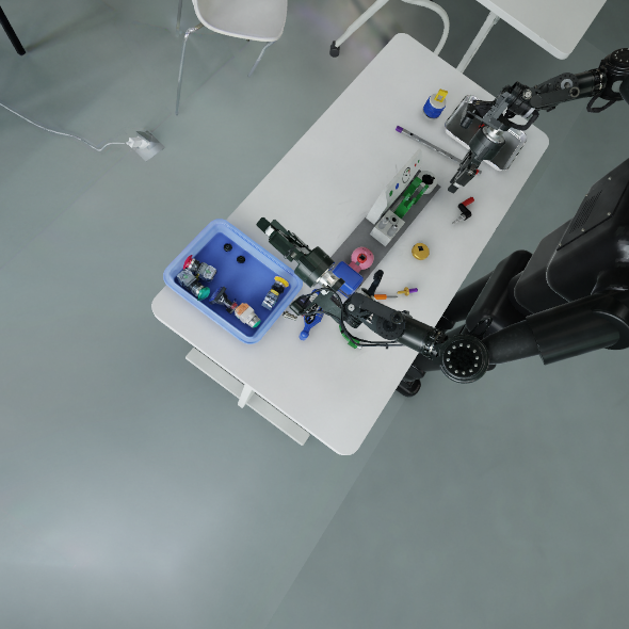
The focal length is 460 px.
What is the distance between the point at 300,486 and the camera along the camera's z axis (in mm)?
1752

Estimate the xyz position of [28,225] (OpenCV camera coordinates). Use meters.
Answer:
(-1.135, -0.352, 1.832)

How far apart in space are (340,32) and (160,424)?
2.132 m

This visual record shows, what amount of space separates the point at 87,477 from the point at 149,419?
27.5 cm

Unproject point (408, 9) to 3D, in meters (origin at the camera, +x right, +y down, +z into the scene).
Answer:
(0.520, -1.685, 2.575)

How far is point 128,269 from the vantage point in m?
1.860

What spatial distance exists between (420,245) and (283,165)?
0.434m

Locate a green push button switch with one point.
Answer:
[192, 284]

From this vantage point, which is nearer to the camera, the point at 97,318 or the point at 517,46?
the point at 97,318

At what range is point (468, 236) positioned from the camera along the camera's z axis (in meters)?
1.323

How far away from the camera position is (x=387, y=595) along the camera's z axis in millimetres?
1703

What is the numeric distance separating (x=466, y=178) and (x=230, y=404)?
1157mm

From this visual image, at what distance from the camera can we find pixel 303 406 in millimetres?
1095

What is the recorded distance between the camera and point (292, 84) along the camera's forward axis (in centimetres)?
227.6

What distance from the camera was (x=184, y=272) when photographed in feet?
3.614

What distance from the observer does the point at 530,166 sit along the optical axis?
1440 millimetres

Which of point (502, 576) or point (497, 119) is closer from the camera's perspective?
point (497, 119)

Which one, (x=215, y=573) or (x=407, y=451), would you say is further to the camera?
(x=407, y=451)
